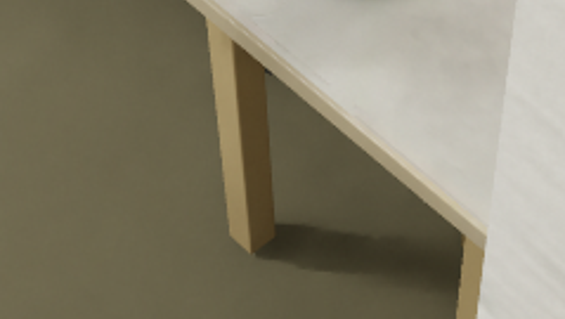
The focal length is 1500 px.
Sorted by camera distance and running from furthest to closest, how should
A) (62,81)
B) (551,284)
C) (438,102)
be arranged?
(62,81) → (438,102) → (551,284)

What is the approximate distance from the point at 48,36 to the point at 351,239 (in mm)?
709

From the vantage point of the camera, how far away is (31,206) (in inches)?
99.33

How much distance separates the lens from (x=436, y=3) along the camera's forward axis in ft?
5.72

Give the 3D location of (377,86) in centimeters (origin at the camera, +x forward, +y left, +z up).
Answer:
(167.3, -10.6, 8.2)

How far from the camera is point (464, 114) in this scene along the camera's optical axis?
1.65 m

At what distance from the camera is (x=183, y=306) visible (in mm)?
2396

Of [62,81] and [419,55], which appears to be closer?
[419,55]

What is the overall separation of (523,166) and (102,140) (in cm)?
170.6

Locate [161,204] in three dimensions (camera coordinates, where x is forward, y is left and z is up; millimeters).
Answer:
(2516, 201, -75)

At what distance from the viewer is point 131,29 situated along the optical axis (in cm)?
275.4

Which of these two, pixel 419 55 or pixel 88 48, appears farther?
pixel 88 48

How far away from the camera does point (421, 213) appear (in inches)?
97.85

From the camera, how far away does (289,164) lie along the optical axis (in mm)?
2557

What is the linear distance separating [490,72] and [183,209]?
3.075 feet

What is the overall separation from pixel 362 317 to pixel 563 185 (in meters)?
1.46

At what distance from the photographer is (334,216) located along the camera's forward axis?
8.166 feet

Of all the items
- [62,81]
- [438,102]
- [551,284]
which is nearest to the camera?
[551,284]

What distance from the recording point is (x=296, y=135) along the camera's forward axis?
8.506 ft

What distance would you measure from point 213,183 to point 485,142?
38.55 inches

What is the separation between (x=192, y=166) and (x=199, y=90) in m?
0.17

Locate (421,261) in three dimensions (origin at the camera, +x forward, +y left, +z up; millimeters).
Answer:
(2430, -226, -164)

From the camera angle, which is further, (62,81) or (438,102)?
(62,81)
